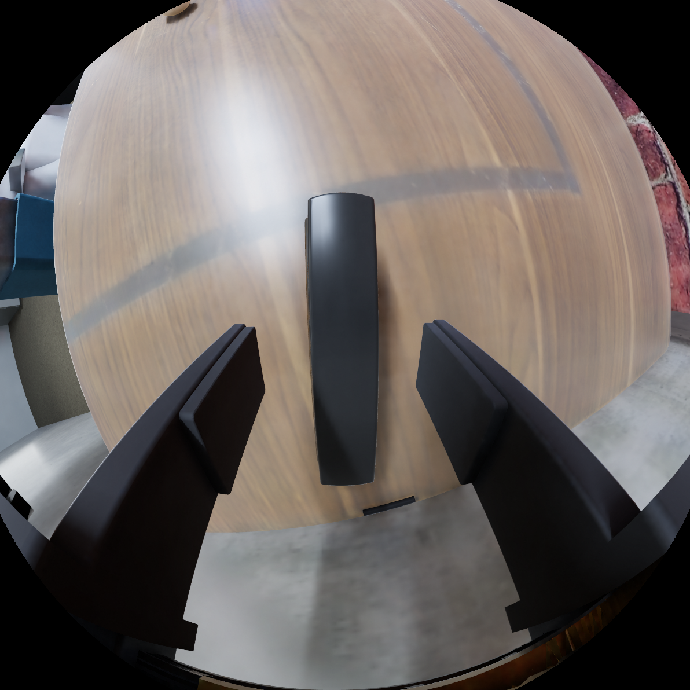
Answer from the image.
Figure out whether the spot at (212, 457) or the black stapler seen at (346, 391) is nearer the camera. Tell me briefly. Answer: That would be the spot at (212, 457).
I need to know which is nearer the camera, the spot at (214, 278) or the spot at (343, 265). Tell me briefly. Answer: The spot at (343, 265) is in front.
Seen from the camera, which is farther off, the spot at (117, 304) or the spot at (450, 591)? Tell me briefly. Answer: The more distant is the spot at (117, 304).
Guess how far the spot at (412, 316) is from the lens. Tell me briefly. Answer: That's 15.5cm.
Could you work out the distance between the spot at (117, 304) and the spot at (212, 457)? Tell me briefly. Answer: Best guess: 18.6cm.
